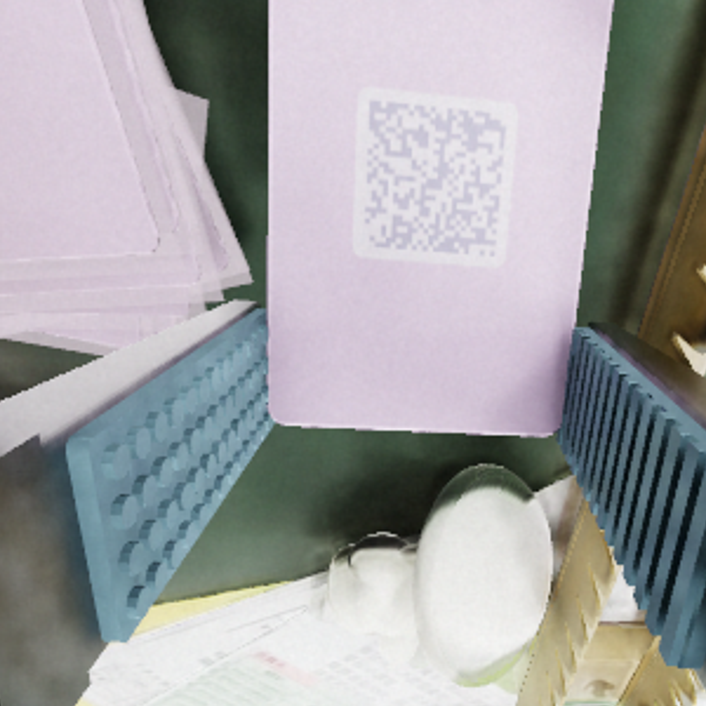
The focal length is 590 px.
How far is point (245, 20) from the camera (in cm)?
10.8
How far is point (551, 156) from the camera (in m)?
0.099
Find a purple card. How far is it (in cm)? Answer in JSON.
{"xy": [483, 175], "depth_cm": 9.8}
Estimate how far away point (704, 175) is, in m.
0.104
